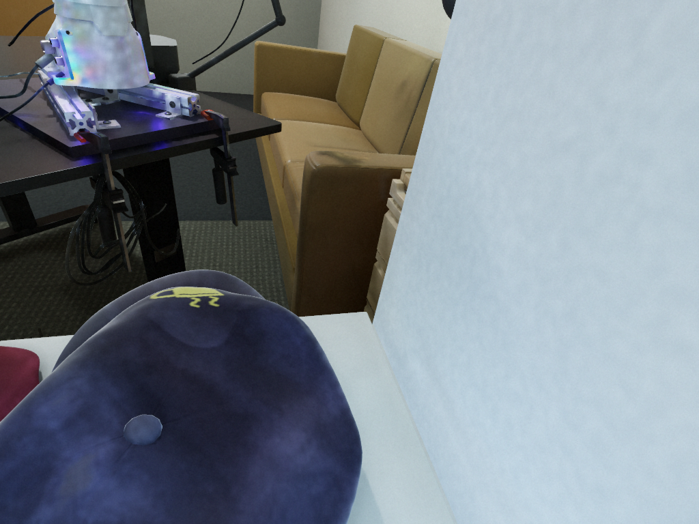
What's the z-distance of the spot at (x=526, y=45) from the camera?
Answer: The depth is 17.3 cm.
The spot at (x=403, y=106) is how far from the camera?
Answer: Looks like 165.0 cm.
Length of the straight line joining the spot at (x=343, y=340) and the spot at (x=217, y=131)?
Answer: 66.6 cm or so.
Is the spot at (x=217, y=131) or is the spot at (x=687, y=15) the farther one from the camera?
Answer: The spot at (x=217, y=131) is more distant.
Which is closer to the camera if you compare the spot at (x=343, y=340) and the spot at (x=124, y=153)?
Answer: the spot at (x=343, y=340)
please estimate depth for the spot at (x=358, y=509)
Answer: About 24.1 cm.
What is the true 3D distance from the spot at (x=124, y=153) to the spot at (x=687, y=15)?
Answer: 76.1 cm or so.
